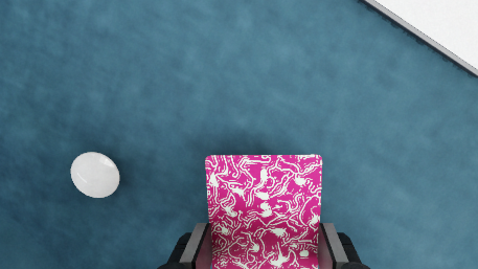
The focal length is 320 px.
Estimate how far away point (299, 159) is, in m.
0.15
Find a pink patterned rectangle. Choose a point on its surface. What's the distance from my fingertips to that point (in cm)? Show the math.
Where the fingertips would meet: at (264, 242), depth ≈ 16.6 cm
Pink patterned rectangle: at (257, 195), depth ≈ 16.0 cm
Forward = object depth - fingertip depth = 16.0 - 16.6 = -0.6 cm
Right of the fingertips ≈ -0.3 cm
Down from the fingertips ≈ -2.5 cm
Total distance = √(forward² + right² + down²) = √((-0.6)² + (-0.3)² + (-2.5)²) = 2.6 cm
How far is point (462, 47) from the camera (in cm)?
17.5
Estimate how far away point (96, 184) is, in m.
0.19
